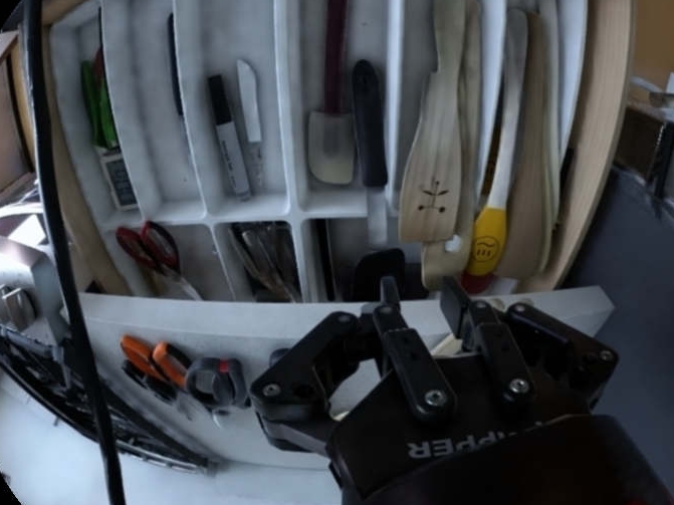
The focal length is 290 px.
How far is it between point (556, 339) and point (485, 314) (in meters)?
0.034

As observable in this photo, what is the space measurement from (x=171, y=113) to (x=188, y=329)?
0.748 feet

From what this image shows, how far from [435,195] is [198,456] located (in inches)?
29.34

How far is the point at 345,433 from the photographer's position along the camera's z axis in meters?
0.066

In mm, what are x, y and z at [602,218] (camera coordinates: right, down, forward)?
(314, -41, 239)

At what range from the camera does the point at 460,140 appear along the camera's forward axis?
0.241 metres

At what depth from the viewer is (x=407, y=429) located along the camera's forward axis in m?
0.064

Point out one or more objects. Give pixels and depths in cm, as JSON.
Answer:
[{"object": "dark handled utensil", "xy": [370, 120], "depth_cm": 24.4}, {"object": "wooden spoon", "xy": [451, 262], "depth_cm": 29.7}, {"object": "wooden spatula", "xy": [425, 215], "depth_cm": 27.1}, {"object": "kitchen utensil", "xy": [490, 231], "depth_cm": 27.7}, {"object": "dark red handled spatula", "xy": [333, 167], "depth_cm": 28.9}]

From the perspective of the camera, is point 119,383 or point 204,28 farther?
point 119,383

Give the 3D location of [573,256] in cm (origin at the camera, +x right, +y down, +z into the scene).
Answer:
(27.6, 0.5, 26.0)

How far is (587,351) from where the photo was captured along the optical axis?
7.4cm

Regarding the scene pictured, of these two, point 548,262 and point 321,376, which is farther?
point 548,262

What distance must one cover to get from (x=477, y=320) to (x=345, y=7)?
0.266m

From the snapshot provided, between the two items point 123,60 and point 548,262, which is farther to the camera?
point 548,262

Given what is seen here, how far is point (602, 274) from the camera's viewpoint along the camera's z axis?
241mm

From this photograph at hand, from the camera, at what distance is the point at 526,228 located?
266 millimetres

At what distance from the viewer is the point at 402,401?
74 mm

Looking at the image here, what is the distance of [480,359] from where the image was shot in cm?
8.7
